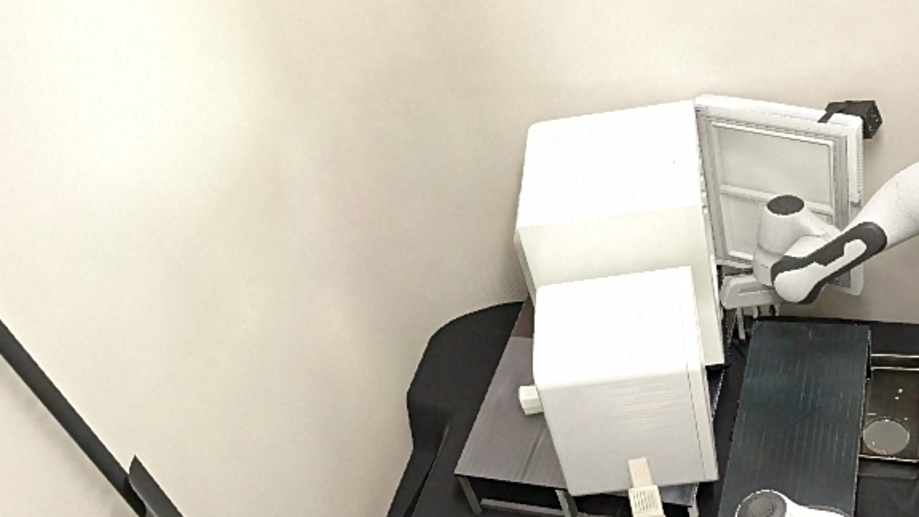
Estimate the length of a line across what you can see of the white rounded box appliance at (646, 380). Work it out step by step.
Actual size ≈ 29.7 cm
Edge pixels: (537, 395), (706, 372)
Apparent size = √((706 - 537)² + (395 - 372)²) = 171 px
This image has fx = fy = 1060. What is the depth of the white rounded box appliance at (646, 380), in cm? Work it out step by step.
Distance from the camera = focal length × actual size / apparent size = 1060 × 29.7 / 171 = 184.1 cm
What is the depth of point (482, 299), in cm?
276.8
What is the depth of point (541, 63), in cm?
221.5
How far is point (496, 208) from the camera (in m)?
2.558
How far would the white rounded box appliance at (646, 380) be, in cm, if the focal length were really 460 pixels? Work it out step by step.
Distance from the camera = focal length × actual size / apparent size = 460 × 29.7 / 171 = 79.9 cm
